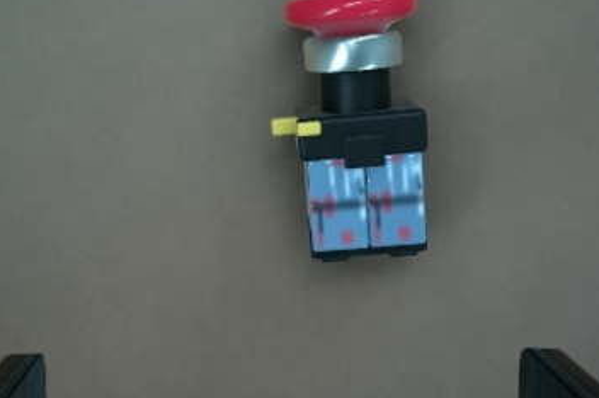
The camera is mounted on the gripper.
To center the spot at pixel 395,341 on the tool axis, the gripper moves 46 millimeters to the right and 37 millimeters down.
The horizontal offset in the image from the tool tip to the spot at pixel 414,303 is 52 millimeters to the right.
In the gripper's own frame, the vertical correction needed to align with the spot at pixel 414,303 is 24 millimeters down.
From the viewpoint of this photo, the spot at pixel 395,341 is 293 millimeters away.
